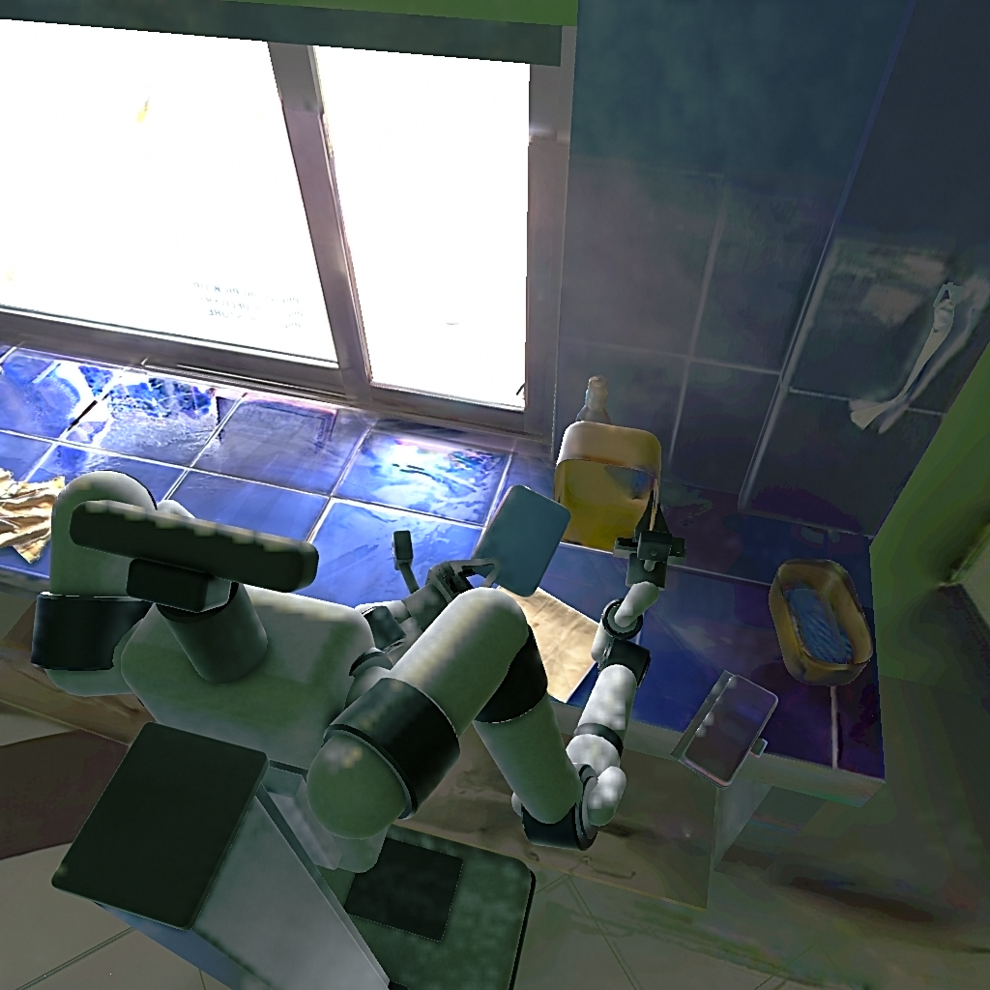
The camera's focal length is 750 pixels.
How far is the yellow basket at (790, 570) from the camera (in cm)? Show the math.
Actual span ≈ 20.4 cm
Edge pixels: (803, 557), (837, 685)
Span in the image = √((837 − 803)² + (685 − 557)²) = 132 px
Depth = focal length × actual span / span in the image = 750 × 20.4 / 132 = 115.9 cm
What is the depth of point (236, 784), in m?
0.576
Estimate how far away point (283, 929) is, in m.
0.714
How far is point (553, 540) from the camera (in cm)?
104.0
